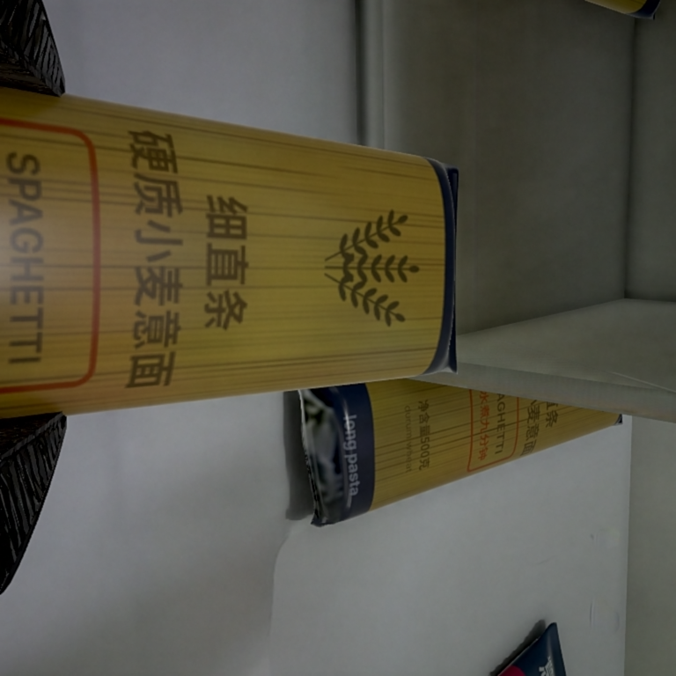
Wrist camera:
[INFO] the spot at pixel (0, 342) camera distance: 17 centimeters
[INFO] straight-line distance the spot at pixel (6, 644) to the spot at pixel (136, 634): 6 centimeters
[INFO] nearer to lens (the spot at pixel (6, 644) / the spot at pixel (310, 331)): the spot at pixel (310, 331)
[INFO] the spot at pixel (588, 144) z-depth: 51 centimeters
